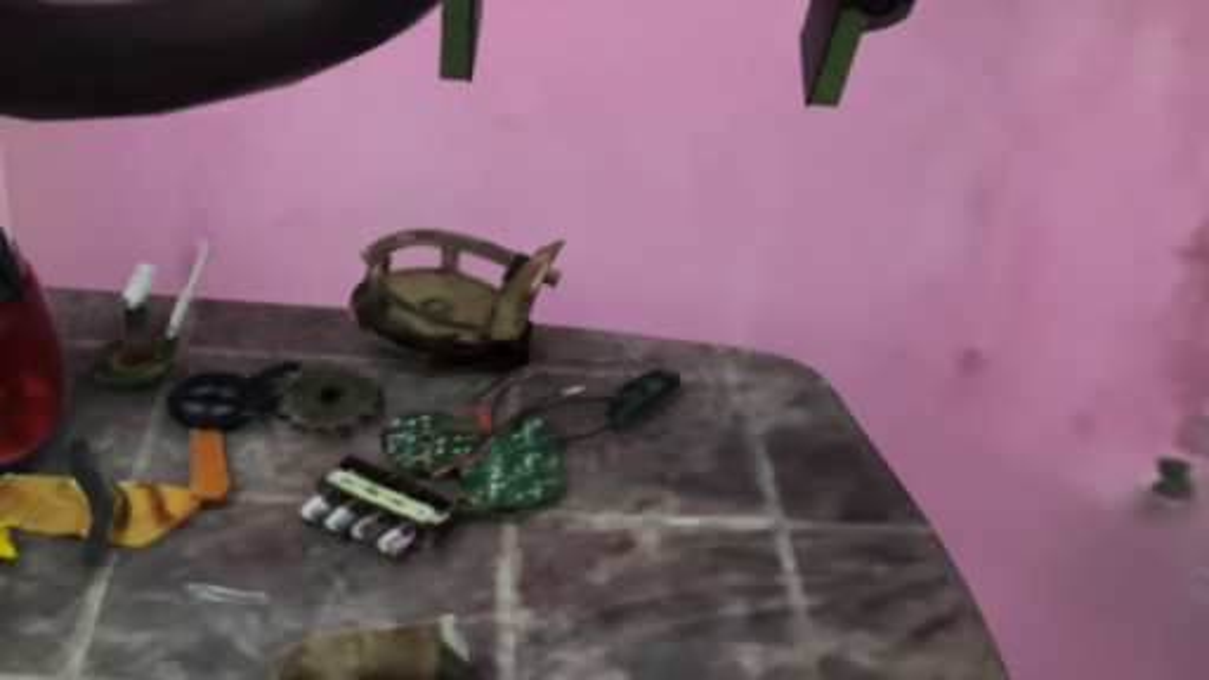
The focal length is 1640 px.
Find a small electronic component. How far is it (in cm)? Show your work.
Position in the image: (395, 511)
Edge pixels: (316, 484), (443, 539)
Apparent span = sqrt((443 - 316)^2 + (539 - 484)^2) = 138 px
True span: about 7.8 cm
Depth = focal length * true span / apparent span = 1640 * 7.8 / 138 = 92.7 cm
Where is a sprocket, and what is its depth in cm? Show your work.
Position in the image: (350, 409)
Edge pixels: (283, 395), (384, 406)
Apparent span = sqrt((384 - 283)^2 + (406 - 395)^2) = 102 px
True span: about 5.9 cm
Depth = focal length * true span / apparent span = 1640 * 5.9 / 102 = 94.9 cm
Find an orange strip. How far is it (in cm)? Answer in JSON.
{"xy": [213, 468], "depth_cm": 88.5}
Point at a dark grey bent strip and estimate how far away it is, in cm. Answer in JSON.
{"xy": [95, 551], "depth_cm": 82.2}
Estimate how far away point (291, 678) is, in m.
0.729
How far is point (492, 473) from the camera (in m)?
0.904
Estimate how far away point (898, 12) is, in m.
0.404
